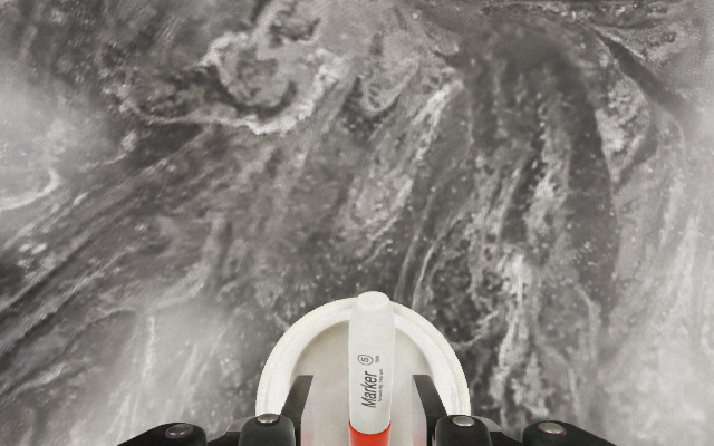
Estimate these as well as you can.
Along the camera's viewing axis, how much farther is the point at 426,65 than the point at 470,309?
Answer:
6.1 centimeters
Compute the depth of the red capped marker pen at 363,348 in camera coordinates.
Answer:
19.4 centimeters
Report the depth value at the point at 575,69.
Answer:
35.9 centimeters
